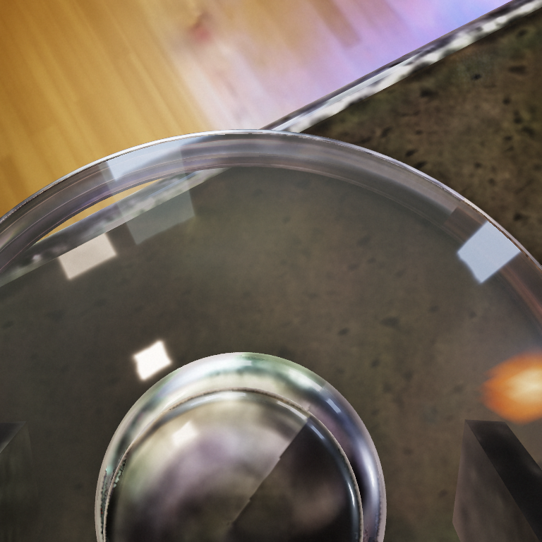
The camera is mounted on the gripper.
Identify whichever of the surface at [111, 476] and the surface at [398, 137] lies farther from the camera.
surface at [398, 137]
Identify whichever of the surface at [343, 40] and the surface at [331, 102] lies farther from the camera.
surface at [343, 40]
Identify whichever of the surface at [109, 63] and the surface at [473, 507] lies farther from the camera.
surface at [109, 63]
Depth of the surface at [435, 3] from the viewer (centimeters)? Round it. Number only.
128
